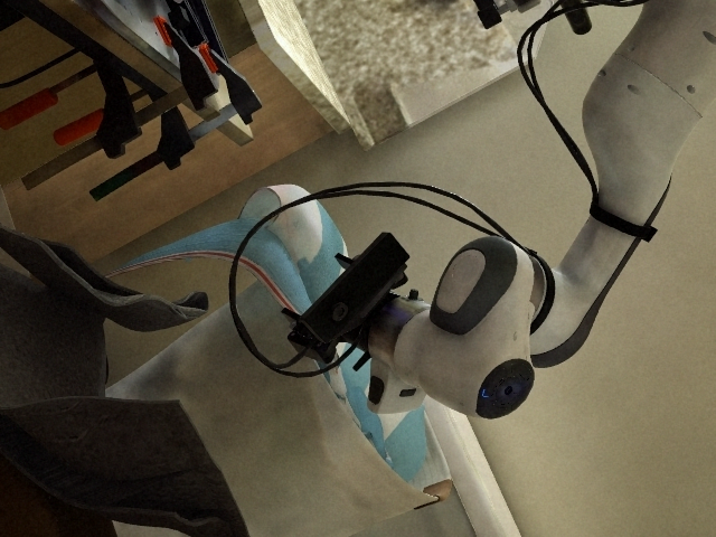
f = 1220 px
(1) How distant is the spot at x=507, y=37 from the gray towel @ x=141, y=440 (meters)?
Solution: 1.68m
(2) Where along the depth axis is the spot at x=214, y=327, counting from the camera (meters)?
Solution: 1.60m
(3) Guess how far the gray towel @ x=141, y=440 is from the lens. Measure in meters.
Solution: 0.82m
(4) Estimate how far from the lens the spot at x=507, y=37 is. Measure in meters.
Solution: 2.35m
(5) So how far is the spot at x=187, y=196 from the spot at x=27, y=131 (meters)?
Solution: 0.37m
